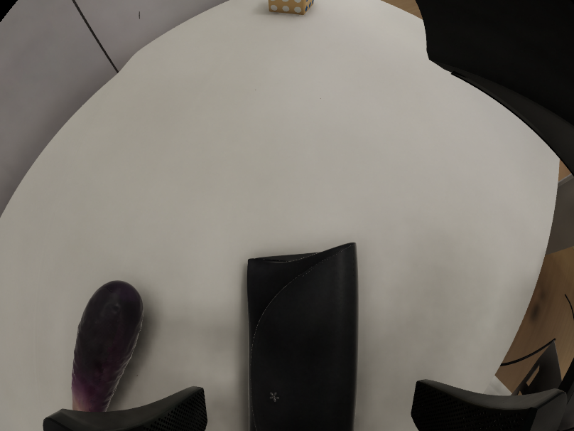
Operator: delta depth point (x=332, y=66) vs the purple eggplant at (x=99, y=377), in centimeters? Roughly is fine. Format: JSON
Robot: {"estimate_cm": 14}
Operator: Give me the depth of point (x=383, y=263). Give it in centimeters. Roughly is fine. Format: JSON
Robot: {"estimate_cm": 17}
Operator: Work out how far point (x=168, y=172) is from the camera's viewpoint. Give it in centimeters. Roughly is fine. Format: JSON
Robot: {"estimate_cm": 20}
Operator: Next, the distance between the black case at (x=290, y=421) and the purple eggplant at (x=99, y=377). Give it in centimeters. Roughly is fine. Format: JSON
Robot: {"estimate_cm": 13}
Operator: What's the distance between point (x=434, y=16) and point (x=378, y=53), in centimeters? Roughly is fine. Format: JSON
Robot: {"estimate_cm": 33}
Operator: Distance from camera to point (x=533, y=185) minus distance to the black case at (x=290, y=421): what is it, in centimeters? Roughly is fine. Format: JSON
Robot: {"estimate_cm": 9}
